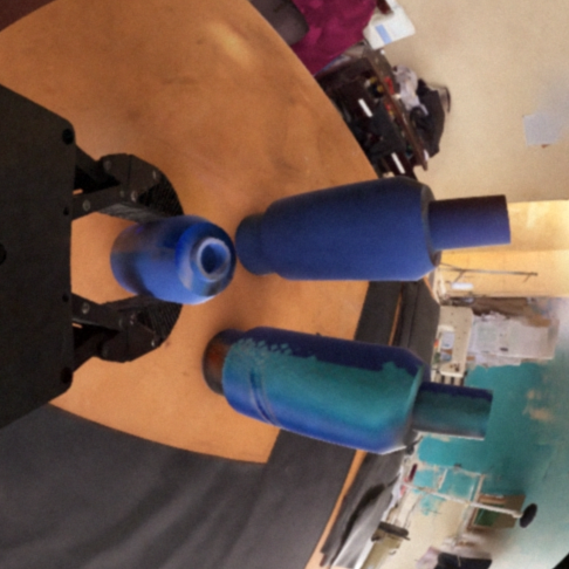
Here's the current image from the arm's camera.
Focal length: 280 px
Could you estimate how far the small blue thread cone located at [149, 249] is from the camera in millimetres?
125 mm, roughly.
Could you estimate how far the large blue cylinder located at [377, 240] is from the camera in millimetres?
152 mm, roughly.
Could you estimate how far the surface at [234, 150] is from the camera in millimetres?
279 mm, roughly.
Could you estimate how far the surface at [364, 440] is from the camera in millimetres?
138 mm, roughly.
Could you estimate how far the surface at [238, 73] is from the camera in millimetres?
279 mm, roughly.
Could you estimate how far the surface at [293, 473] is from the camera in millimetres?
335 mm, roughly.
how far away is the surface at [159, 395] from the camera in this shot
(Unit: millimetres)
That's 217 mm.
